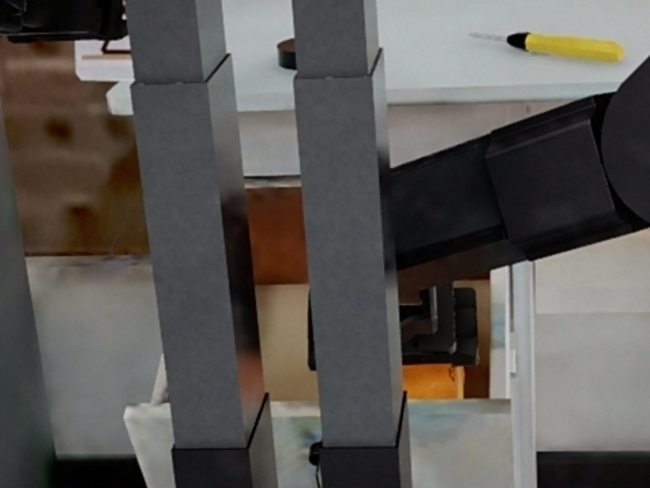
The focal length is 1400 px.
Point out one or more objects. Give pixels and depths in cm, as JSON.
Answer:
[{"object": "yellow handled screwdriver", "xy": [612, 49], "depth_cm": 120.3}]

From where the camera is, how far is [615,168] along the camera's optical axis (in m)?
0.82

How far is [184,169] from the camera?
82.0 centimetres

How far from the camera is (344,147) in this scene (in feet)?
2.63

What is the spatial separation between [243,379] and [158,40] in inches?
8.63

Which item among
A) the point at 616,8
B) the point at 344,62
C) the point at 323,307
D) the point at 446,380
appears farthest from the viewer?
the point at 616,8

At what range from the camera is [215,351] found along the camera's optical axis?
0.86 meters

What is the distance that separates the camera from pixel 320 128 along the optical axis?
801mm

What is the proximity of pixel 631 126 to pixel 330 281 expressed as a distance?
19.8 centimetres

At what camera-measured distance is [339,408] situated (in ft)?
2.83

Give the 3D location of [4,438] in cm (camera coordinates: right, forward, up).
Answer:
(-40.7, 179.8, -24.7)

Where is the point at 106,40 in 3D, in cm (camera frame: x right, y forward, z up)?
(-16.2, 105.7, 15.2)

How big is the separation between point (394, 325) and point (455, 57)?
45.0 centimetres

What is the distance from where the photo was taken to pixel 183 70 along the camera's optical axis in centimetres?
80.1

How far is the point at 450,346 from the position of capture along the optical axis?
1090 millimetres

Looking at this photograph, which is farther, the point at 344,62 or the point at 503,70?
the point at 503,70

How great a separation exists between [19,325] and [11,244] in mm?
108

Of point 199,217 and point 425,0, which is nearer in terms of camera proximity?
point 199,217
